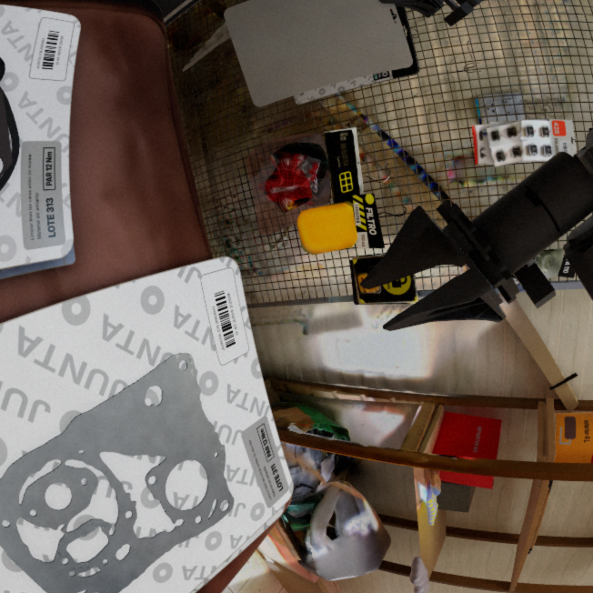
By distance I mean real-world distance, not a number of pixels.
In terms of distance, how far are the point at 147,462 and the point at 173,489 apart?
0.032m

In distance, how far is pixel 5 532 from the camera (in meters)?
0.124

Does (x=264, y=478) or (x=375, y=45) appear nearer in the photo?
(x=264, y=478)

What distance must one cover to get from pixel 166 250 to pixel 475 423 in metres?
1.079

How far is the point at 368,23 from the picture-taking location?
0.577 meters

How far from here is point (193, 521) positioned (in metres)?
0.234

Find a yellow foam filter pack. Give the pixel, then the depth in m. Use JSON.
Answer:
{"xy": [356, 219], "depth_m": 0.906}

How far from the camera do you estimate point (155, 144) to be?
0.766 ft

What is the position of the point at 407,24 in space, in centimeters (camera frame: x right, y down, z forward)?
(23.7, -66.2, 65.9)

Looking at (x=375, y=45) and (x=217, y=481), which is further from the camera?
(x=375, y=45)

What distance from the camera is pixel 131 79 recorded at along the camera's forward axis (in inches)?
8.24

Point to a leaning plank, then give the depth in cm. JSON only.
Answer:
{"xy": [552, 370], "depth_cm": 82.4}

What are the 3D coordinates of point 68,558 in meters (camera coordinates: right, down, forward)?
(-0.151, 0.157, 0.150)

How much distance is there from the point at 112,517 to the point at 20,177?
210mm

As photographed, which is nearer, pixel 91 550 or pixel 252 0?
pixel 91 550

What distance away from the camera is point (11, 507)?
13.1 centimetres

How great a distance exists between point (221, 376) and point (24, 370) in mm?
152

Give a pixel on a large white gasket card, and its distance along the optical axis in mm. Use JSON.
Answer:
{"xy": [42, 579], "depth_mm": 131}

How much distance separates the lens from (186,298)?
250mm

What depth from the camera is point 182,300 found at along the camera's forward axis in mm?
247
